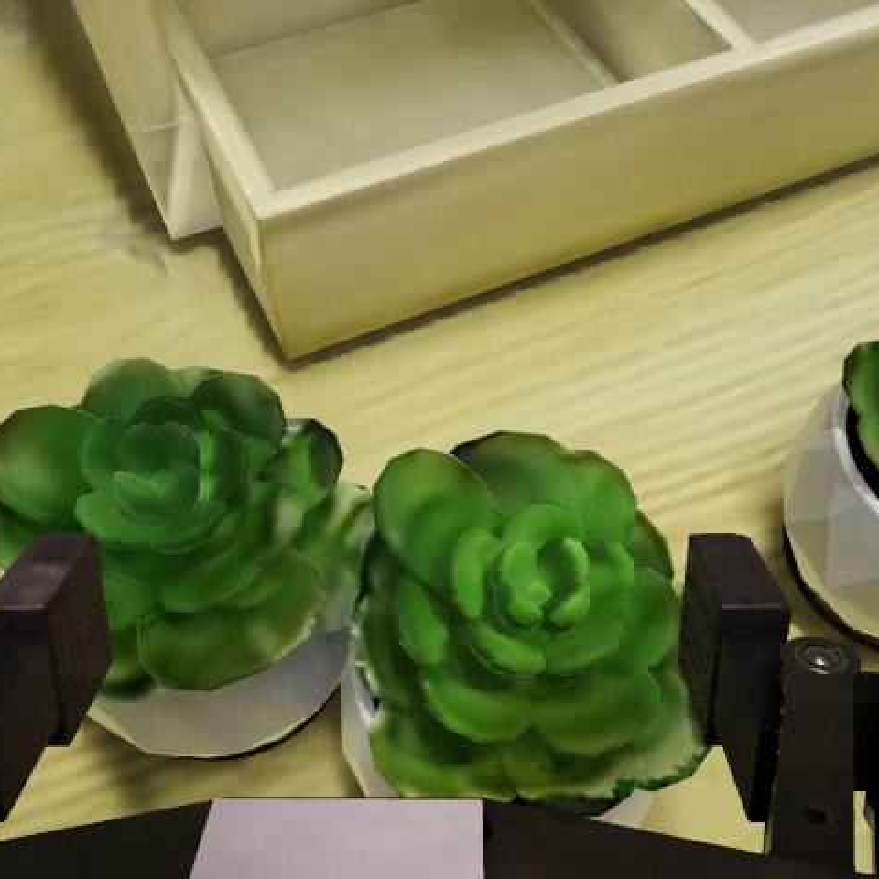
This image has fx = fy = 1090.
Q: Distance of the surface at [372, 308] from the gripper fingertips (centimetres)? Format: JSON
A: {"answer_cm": 15.6}
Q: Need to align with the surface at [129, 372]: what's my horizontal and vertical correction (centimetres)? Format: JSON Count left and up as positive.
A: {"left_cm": 5.3, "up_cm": 0.3}
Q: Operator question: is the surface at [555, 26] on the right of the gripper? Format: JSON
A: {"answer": true}
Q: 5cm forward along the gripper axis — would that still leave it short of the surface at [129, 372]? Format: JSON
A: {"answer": true}
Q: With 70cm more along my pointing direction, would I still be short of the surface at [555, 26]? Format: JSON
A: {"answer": false}
